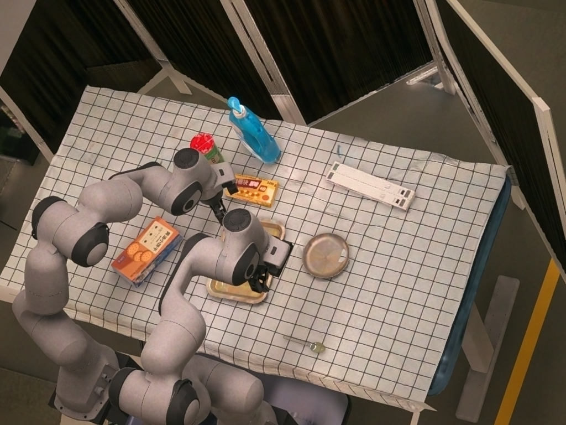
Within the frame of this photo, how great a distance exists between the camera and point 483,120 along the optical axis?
4444mm

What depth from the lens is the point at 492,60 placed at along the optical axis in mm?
3654

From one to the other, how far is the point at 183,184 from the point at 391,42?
1.11 meters

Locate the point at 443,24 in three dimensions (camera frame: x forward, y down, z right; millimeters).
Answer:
(3945, -479, 408)

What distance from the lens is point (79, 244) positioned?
378.4cm

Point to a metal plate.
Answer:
(323,265)

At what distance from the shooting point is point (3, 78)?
480.3 cm

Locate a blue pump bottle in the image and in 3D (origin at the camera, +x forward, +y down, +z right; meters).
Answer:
(262, 145), at (4.378, -0.189, -0.057)

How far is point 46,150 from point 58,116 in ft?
0.60

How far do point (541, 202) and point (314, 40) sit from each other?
0.92 metres

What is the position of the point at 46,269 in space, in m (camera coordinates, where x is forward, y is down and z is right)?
(3.815, 0.140, -0.583)

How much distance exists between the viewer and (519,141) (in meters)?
4.00

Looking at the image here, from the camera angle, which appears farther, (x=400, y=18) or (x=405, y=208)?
(x=400, y=18)

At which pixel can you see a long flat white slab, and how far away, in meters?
(372,182), 4.368 meters

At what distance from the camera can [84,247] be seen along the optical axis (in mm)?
3781

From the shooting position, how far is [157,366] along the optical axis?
3.50m

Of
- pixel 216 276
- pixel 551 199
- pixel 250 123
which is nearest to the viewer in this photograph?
pixel 216 276

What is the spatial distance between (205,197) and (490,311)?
1136 mm

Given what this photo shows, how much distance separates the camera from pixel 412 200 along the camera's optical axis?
14.186ft

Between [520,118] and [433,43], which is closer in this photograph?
[520,118]
